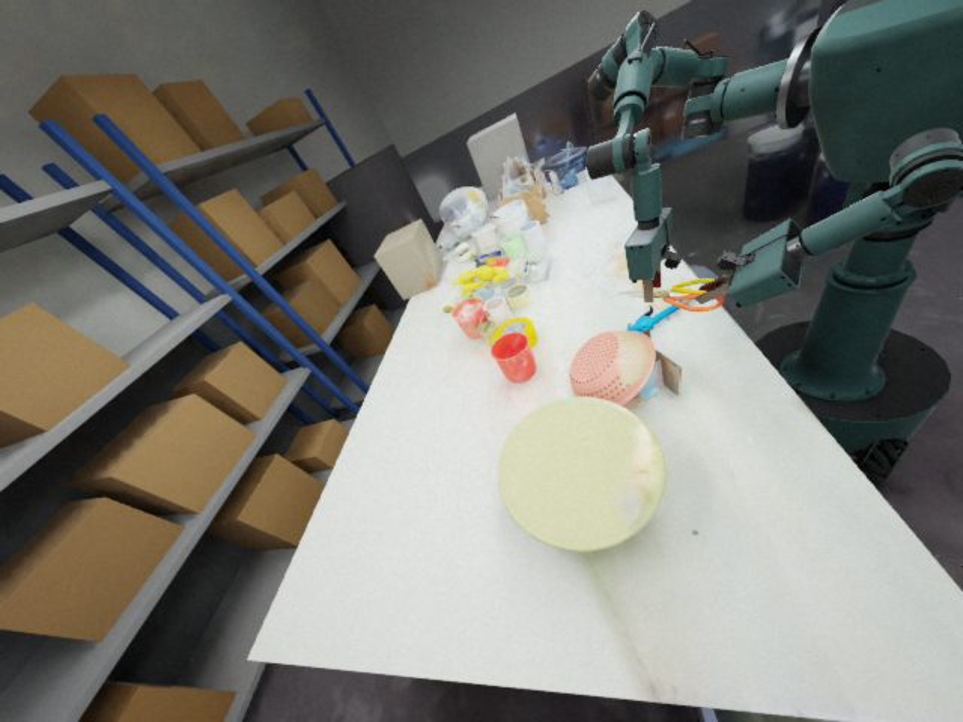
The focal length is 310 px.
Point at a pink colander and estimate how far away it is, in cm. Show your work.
Location: (613, 360)
Edges: (573, 357), (651, 373)
Span in pixels = sqrt((651 - 573)^2 + (373 - 357)^2) = 80 px
Actual span ≈ 19.0 cm
Depth = focal length * actual span / span in pixels = 310 * 19.0 / 80 = 73.6 cm
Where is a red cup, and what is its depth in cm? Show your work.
Location: (522, 357)
Edges: (505, 335), (522, 381)
Span in pixels = sqrt((522 - 505)^2 + (381 - 335)^2) = 49 px
Actual span ≈ 15.1 cm
Depth = focal length * actual span / span in pixels = 310 * 15.1 / 49 = 95.5 cm
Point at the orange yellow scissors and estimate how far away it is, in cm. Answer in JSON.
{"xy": [694, 294], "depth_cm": 64.9}
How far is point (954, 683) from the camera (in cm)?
35.1
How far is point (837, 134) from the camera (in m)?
0.65
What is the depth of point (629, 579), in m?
0.53
